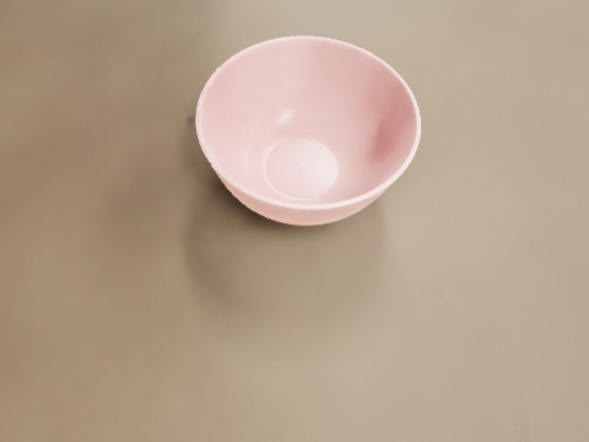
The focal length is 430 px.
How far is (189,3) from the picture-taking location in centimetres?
35.8

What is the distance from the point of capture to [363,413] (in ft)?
0.70

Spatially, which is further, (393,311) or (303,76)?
(303,76)

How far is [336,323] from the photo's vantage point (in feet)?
0.77

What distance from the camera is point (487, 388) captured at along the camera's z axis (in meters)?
0.22

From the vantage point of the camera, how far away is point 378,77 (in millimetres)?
258

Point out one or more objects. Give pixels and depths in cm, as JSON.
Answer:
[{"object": "pink bowl", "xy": [295, 167], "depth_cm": 27.5}]

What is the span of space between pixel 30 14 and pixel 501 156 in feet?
1.24

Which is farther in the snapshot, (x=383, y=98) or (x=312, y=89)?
(x=312, y=89)

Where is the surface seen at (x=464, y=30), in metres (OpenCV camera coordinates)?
(0.136, -0.153, 0.354)

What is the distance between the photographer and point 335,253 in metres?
0.25

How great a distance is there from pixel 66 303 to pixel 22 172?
10.0 centimetres

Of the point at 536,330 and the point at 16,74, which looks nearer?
the point at 536,330

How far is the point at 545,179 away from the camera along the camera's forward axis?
11.29 inches

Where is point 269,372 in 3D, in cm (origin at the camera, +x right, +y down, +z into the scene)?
(-1.3, 7.7, 22.0)

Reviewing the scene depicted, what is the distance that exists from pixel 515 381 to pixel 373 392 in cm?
7.3

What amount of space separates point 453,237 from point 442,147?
0.220 feet

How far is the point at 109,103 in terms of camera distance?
0.30 metres
